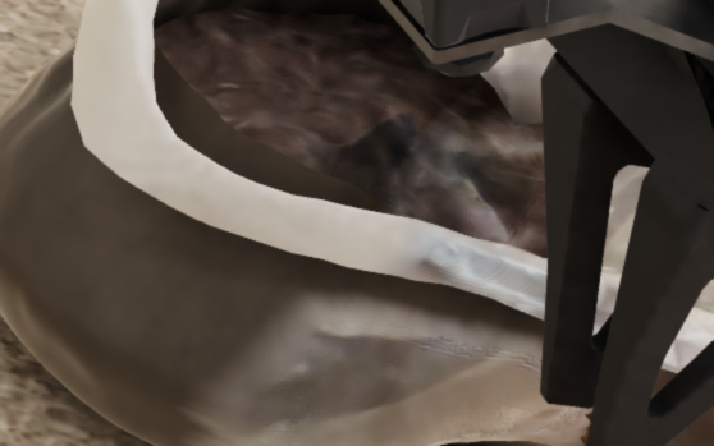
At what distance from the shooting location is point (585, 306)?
2.736 ft

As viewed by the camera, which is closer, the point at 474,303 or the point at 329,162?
the point at 474,303

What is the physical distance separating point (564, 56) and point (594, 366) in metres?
0.074

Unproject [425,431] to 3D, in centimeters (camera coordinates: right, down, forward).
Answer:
(1.6, 5.0, 93.3)

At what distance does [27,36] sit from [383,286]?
0.264 metres

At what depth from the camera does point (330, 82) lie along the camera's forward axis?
3.554 ft

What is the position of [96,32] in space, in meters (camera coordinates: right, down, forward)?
(-0.063, -0.046, 0.942)

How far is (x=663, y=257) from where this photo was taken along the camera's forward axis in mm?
785

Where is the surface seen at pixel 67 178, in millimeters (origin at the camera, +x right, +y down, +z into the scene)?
(-71, -11, 954)

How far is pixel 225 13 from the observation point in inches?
43.32

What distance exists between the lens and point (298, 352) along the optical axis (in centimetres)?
92.5

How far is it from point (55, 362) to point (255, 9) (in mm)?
189

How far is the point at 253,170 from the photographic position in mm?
924

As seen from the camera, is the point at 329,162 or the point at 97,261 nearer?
the point at 97,261

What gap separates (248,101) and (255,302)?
0.471 feet

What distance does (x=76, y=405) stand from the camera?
97.8 cm

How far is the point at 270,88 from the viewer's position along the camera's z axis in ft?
3.504

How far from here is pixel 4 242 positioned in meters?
0.962

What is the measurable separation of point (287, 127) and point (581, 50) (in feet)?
0.818

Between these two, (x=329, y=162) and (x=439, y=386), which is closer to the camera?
(x=439, y=386)
